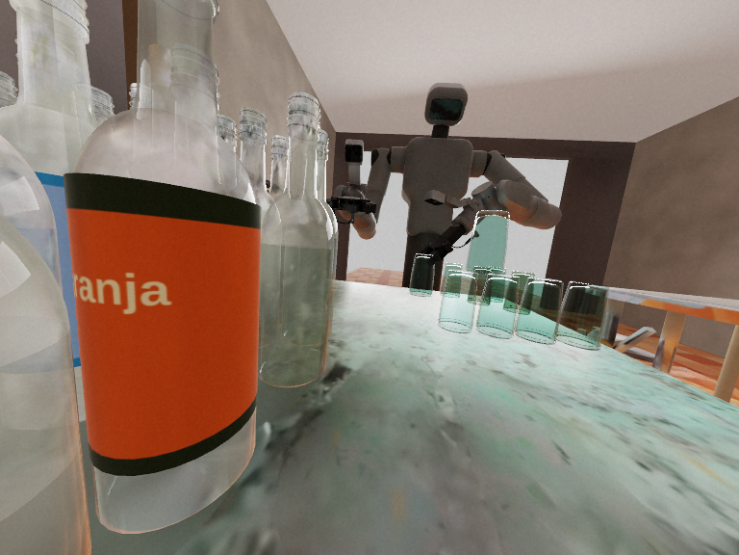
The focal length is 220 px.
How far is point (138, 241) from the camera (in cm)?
8.3
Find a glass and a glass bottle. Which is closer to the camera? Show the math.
Glass: pixel (418, 288), depth: about 59.6 cm
Glass bottle: pixel (130, 185), depth: about 8.0 cm
Comparison: 8.0 < 59.6
Answer: glass bottle
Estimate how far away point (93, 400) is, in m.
0.092
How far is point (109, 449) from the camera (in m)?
0.093
